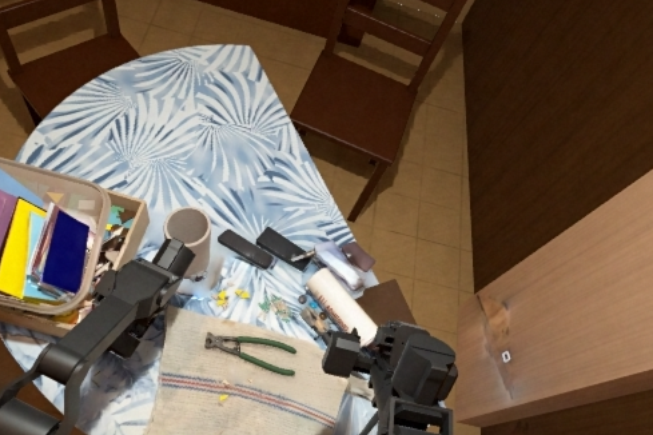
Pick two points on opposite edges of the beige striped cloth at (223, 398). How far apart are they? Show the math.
Real size ≈ 35.0 cm
Edge pixels: (161, 385), (335, 423)
Apparent size = √((335 − 161)² + (423 − 385)²) = 178 px
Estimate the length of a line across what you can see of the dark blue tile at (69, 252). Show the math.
Real size ≈ 6.5 cm
Edge pixels: (49, 247), (85, 256)
Apparent size = √((85 − 49)² + (256 − 247)²) = 37 px
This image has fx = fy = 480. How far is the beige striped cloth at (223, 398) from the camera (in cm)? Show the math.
Depth = focal length × real size / apparent size = 480 × 35.0 / 178 = 94.4 cm
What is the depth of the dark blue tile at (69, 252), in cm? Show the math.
Depth = focal length × real size / apparent size = 480 × 6.5 / 37 = 84.3 cm
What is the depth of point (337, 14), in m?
1.679
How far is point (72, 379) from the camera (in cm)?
54.7
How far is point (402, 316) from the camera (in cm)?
109.4
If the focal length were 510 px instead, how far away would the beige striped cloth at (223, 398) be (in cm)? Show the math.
Depth = focal length × real size / apparent size = 510 × 35.0 / 178 = 100.3 cm
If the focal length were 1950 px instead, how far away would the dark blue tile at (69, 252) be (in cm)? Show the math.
Depth = focal length × real size / apparent size = 1950 × 6.5 / 37 = 342.6 cm
